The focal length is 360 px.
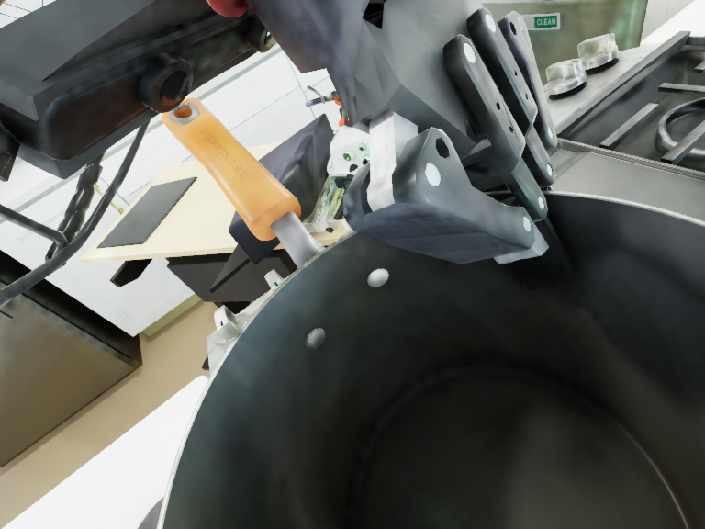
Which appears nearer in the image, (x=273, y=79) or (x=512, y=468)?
(x=512, y=468)

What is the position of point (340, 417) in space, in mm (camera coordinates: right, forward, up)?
(-7, 198, -84)

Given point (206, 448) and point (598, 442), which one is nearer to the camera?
point (206, 448)

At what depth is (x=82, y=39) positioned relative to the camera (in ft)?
0.35

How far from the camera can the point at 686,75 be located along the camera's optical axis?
48.4 cm

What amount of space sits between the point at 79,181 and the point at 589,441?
350mm

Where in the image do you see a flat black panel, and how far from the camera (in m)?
(148, 206), 1.290 m

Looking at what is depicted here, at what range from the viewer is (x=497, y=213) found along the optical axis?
0.342 feet

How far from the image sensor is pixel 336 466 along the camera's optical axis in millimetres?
197

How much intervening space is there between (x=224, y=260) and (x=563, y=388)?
3.144ft

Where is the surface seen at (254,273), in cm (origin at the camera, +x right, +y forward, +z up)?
(-28.0, 103.3, -2.5)

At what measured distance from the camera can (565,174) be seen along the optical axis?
1.290 ft

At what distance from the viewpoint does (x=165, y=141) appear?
1.49 meters

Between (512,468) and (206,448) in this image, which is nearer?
(206,448)

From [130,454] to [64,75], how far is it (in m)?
0.41

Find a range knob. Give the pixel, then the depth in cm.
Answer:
[567, 72], 52.0 cm

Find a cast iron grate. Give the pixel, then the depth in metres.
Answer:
[606, 93], 0.453 metres

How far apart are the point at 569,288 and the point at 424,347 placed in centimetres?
8.8

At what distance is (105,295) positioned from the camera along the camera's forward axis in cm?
167.5

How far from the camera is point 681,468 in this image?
0.16 metres
